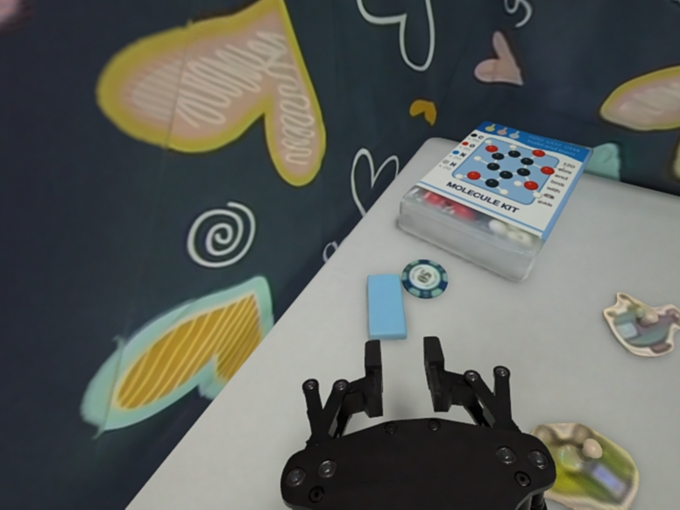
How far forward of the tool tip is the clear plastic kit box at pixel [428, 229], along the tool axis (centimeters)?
15.4

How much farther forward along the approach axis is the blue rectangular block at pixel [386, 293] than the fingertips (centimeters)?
10.1

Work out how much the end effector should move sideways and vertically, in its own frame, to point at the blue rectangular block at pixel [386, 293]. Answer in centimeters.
left 0.4, down 2.4

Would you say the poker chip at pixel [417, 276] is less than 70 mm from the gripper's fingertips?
No

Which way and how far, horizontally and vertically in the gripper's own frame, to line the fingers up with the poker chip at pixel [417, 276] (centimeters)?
right 2.4, down 2.0

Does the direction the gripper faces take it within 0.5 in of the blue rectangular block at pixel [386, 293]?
No

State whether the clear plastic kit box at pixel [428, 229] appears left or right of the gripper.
right

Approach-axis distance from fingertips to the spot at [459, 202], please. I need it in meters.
0.157

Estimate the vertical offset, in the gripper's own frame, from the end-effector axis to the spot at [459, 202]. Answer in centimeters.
up 3.6

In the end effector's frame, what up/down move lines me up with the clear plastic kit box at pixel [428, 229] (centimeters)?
up 1.2

